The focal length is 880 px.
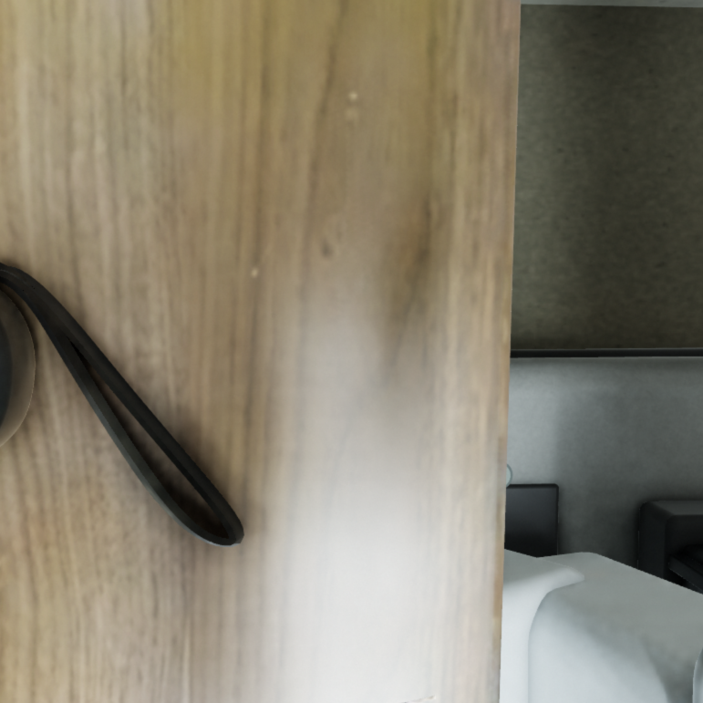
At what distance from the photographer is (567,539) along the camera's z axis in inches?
38.78

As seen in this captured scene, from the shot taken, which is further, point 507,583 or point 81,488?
point 507,583

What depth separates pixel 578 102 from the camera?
1.172 meters

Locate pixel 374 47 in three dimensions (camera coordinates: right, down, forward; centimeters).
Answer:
(0.7, -9.8, 29.1)

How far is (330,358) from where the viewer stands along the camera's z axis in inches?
11.57

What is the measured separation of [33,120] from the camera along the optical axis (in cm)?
28.6

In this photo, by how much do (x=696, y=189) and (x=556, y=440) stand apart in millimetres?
434

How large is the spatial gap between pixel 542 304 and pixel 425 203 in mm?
914

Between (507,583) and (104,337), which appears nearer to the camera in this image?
(104,337)

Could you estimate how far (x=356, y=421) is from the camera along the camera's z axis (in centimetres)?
29.5

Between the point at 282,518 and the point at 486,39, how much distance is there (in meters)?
0.171

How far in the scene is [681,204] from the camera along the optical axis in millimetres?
1185

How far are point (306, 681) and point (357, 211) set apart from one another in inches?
6.35

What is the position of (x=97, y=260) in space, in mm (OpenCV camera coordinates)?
(-84, -30, 288)

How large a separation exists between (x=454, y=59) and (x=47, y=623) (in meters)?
0.232

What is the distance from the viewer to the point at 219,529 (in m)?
0.294

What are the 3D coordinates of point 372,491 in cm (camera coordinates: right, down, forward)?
(0.7, 4.8, 29.6)

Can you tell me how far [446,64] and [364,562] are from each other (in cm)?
16.7

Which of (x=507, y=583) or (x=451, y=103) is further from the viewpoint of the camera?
(x=507, y=583)

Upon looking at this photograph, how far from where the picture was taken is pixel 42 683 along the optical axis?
0.958ft

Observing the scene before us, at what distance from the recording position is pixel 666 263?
118.6 cm
